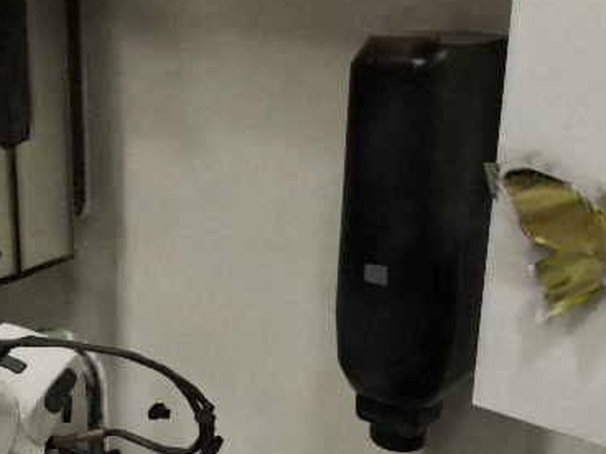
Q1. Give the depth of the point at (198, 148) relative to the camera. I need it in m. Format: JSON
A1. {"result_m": 0.938}

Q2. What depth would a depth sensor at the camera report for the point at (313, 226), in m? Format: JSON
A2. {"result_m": 0.883}

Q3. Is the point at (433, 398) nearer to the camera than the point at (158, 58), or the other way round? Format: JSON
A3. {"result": "point at (433, 398)"}

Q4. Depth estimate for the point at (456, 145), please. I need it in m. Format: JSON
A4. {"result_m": 0.686}

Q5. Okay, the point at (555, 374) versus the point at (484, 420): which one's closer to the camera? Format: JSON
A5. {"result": "point at (555, 374)"}

